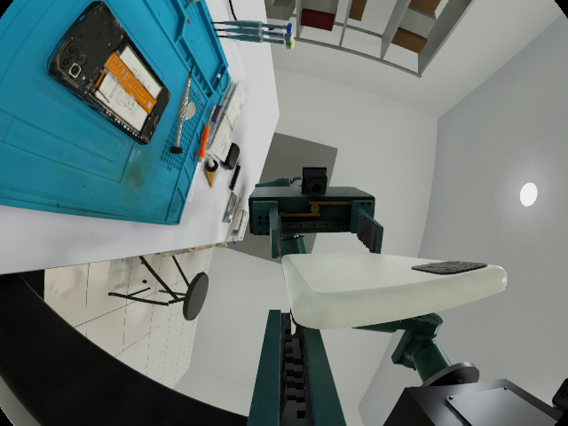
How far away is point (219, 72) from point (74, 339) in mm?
462

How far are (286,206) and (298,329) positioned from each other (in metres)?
0.207

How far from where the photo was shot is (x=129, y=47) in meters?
0.150

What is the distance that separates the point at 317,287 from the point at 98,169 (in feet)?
0.774

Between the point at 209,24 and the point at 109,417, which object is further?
the point at 209,24

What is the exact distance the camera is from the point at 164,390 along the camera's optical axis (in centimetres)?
17.3

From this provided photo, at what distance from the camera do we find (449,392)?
23.4 cm

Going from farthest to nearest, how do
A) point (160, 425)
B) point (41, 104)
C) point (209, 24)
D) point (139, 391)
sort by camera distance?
point (209, 24)
point (139, 391)
point (160, 425)
point (41, 104)

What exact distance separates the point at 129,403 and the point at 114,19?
13.32 inches

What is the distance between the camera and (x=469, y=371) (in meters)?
0.303

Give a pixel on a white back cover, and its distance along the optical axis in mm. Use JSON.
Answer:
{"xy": [362, 295], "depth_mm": 52}

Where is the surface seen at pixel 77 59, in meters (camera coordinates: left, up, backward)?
(0.157, 0.117, -0.103)

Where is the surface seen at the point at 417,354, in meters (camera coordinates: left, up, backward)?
(-0.330, -0.350, -0.449)

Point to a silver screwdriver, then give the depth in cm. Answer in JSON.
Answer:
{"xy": [185, 105], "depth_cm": 28.6}

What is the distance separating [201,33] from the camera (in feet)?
0.854

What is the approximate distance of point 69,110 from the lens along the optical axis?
0.124 meters

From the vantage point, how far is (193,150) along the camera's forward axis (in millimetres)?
377

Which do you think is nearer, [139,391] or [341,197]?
[139,391]

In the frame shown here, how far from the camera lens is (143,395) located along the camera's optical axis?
0.501ft
